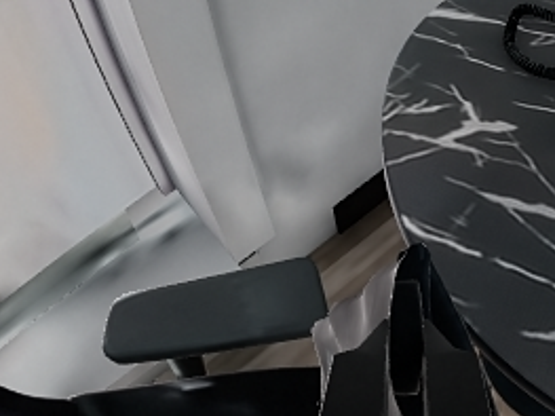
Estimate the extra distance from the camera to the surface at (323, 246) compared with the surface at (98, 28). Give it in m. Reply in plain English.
The offset in depth of the surface at (323, 246) relative to the surface at (98, 28) is 0.416 m.
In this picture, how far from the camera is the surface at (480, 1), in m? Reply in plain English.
The surface at (480, 1) appears at a camera distance of 0.674 m.
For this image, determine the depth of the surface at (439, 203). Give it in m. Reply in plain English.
The distance between the lens and the surface at (439, 203) is 0.492 m.
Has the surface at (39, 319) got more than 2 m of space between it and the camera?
nope
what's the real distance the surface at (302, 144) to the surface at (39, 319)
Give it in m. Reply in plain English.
The straight-line distance between the surface at (302, 144) and the surface at (39, 319) is 0.737 m.
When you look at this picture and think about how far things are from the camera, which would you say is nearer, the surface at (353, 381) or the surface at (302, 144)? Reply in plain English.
Checking the surface at (353, 381) against the surface at (302, 144), the one with less depth is the surface at (353, 381).
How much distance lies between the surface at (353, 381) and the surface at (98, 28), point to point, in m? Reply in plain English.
The 3D distance between the surface at (353, 381) and the surface at (98, 28) comes to 0.956 m.
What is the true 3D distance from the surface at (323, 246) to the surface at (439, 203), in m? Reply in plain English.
The Euclidean distance from the surface at (323, 246) to the surface at (439, 203) measures 0.851 m.
